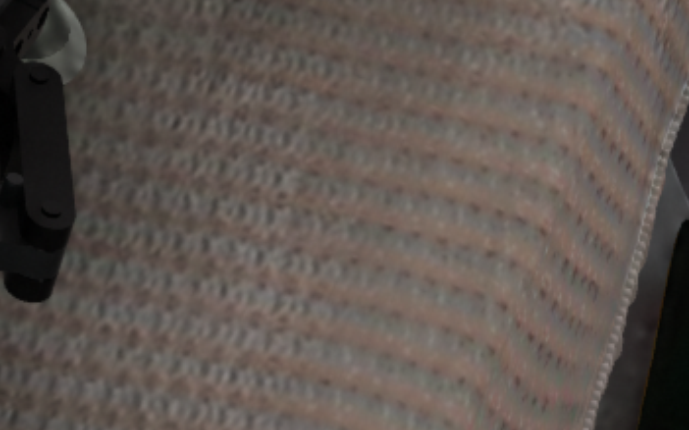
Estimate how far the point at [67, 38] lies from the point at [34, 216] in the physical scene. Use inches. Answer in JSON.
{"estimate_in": 4.3}
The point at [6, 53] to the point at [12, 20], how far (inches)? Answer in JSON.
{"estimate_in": 0.5}
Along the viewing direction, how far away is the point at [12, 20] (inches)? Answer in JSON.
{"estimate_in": 42.0}
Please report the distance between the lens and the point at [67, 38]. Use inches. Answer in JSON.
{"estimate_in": 43.6}
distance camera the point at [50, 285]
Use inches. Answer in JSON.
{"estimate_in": 40.2}
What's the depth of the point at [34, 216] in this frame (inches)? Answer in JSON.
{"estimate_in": 39.7}
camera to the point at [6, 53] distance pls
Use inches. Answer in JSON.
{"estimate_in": 41.6}
